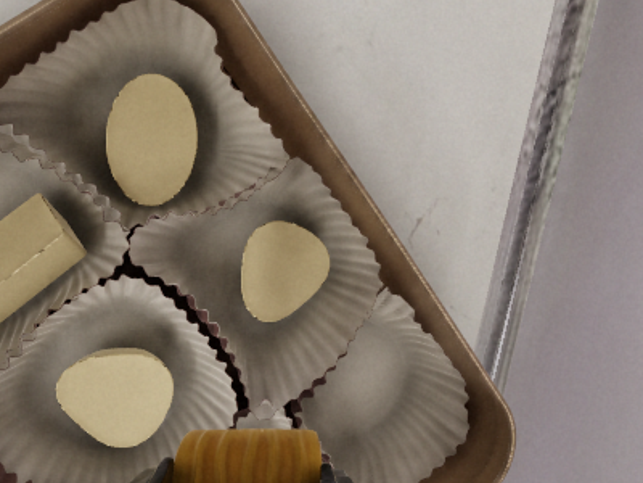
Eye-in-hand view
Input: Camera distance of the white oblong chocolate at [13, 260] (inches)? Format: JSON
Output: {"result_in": 5.5}
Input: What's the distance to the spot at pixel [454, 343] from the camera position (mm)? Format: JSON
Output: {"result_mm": 169}
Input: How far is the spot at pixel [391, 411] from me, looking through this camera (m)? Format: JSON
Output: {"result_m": 0.210}
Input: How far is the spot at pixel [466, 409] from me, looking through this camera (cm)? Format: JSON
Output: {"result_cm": 18.3}
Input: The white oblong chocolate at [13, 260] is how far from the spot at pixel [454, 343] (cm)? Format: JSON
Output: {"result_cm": 13.9}
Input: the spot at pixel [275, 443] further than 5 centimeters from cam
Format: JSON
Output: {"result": true}
